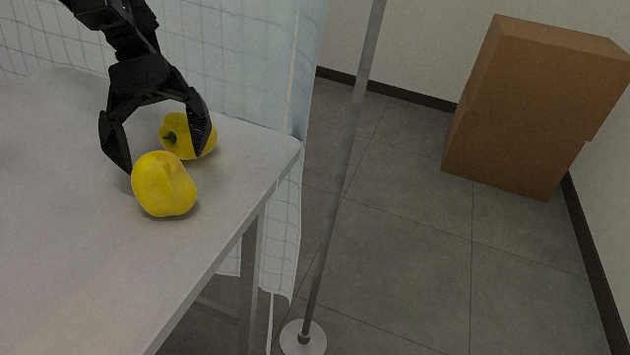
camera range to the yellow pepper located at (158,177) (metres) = 0.5
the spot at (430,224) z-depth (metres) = 1.8
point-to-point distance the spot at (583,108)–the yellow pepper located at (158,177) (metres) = 1.9
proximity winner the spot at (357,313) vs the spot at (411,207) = spot at (357,313)
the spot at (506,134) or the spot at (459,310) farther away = spot at (506,134)
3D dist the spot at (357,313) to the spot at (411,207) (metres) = 0.7
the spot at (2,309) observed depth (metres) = 0.4
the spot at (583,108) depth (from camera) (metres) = 1.7
